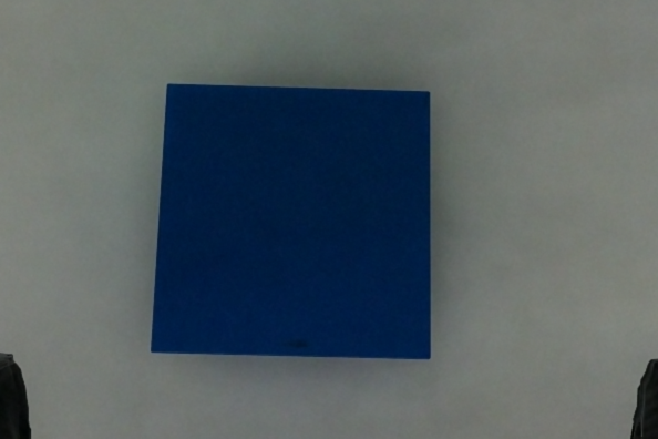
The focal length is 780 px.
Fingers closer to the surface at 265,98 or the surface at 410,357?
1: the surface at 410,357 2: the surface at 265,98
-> 1
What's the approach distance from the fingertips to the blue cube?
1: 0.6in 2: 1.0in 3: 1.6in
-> 3
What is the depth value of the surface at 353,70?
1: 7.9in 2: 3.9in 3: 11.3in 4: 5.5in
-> 1
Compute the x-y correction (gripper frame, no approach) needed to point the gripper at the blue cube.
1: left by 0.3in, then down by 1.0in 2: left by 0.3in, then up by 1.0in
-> 2
